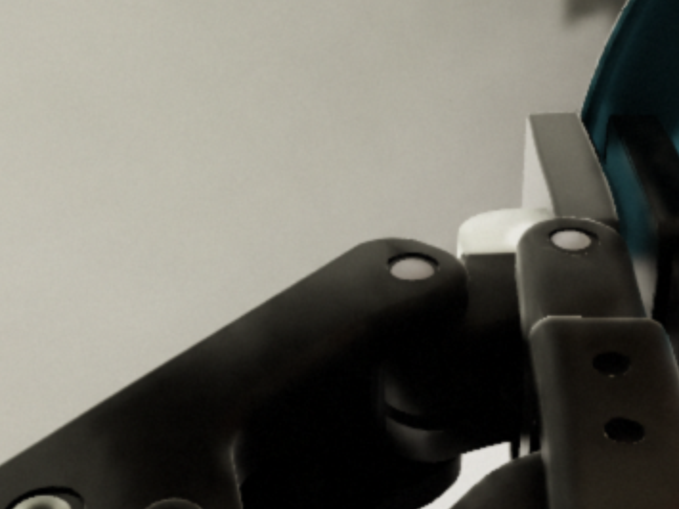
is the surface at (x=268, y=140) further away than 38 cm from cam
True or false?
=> false
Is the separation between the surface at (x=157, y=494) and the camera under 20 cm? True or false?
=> true
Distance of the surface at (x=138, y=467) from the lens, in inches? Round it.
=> 4 in
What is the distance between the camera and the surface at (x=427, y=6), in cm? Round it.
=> 19 cm
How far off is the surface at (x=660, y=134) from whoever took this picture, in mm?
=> 157 mm
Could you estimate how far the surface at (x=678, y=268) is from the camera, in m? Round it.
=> 0.13 m
